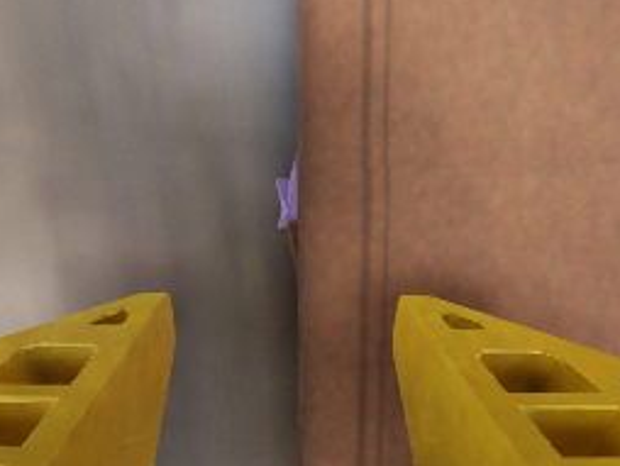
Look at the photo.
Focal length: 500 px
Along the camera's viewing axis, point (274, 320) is 5.1 in out.
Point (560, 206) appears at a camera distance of 4.3 in.
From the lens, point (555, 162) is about 4.3 in away.
